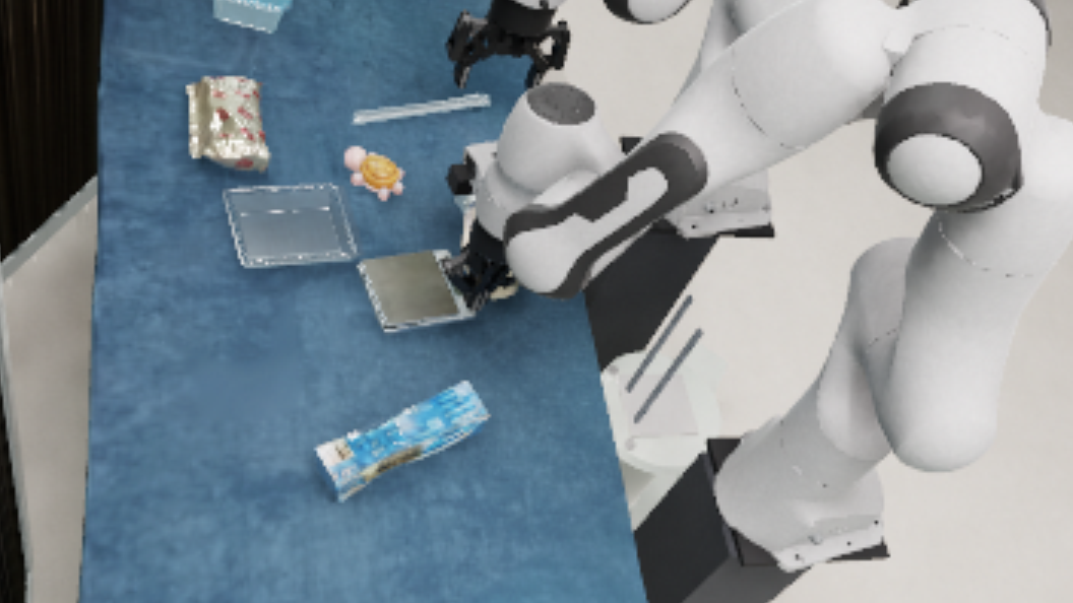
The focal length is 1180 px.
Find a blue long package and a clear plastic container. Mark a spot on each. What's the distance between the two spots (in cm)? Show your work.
Blue long package: pixel (376, 440), depth ≈ 128.6 cm
Clear plastic container: pixel (263, 226), depth ≈ 140.5 cm
Gap across the image ≈ 29.0 cm
Depth gap = 140.5 - 128.6 = 11.9 cm
Total distance = √(gap across the image² + depth gap²) = √(29.0² + 11.9²) = 31.3 cm
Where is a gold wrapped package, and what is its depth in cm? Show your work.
Position in the image: (233, 132)
Edges: (189, 127), (261, 123)
Size in the image = √((261 - 189)² + (127 - 123)²) = 72 px
Real size ≈ 9.1 cm
Depth = focal length · real size / size in the image = 1180 · 9.1 / 72 = 149.1 cm
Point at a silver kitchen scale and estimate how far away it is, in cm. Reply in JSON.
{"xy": [394, 303], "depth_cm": 142.0}
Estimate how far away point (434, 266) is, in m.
1.47
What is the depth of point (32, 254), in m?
2.13
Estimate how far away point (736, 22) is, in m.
1.43
